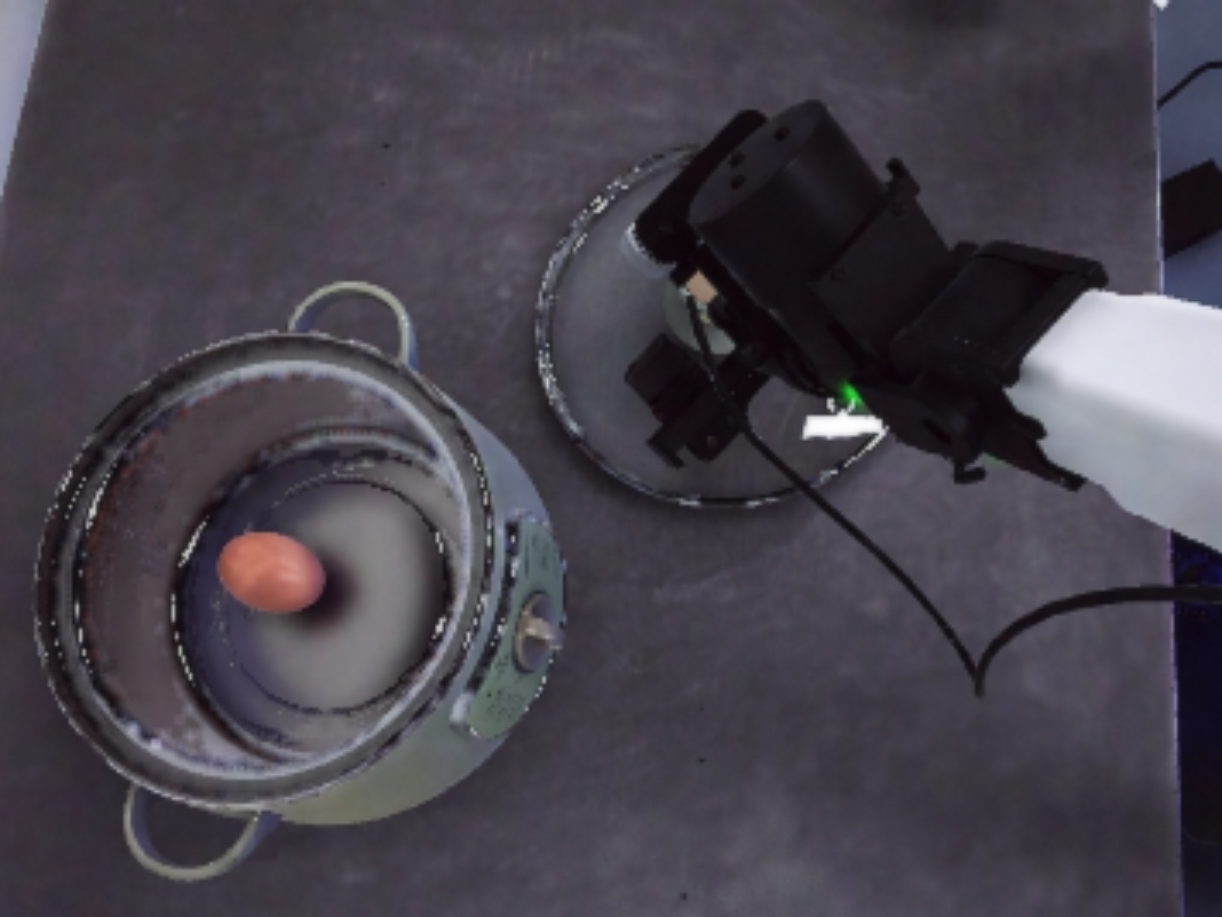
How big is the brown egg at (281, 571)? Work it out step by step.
Real size ≈ 5.3 cm
Edge pixels: (220, 571), (322, 571)
Size in pixels = 322 − 220 = 102 px
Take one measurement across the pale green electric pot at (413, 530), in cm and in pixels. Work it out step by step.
Real size ≈ 25.4 cm
Edge pixels: (58, 703), (523, 470)
Size in pixels = √((523 − 58)² + (703 − 470)²) = 520 px
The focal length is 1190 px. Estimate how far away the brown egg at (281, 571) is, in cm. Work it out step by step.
Depth = focal length × real size / size in pixels = 1190 × 5.3 / 102 = 61.8 cm
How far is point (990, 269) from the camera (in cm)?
37.6
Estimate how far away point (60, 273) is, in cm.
80.2
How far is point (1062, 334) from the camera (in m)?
0.343
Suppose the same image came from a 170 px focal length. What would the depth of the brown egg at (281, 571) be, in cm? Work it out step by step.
Depth = focal length × real size / size in pixels = 170 × 5.3 / 102 = 8.8 cm
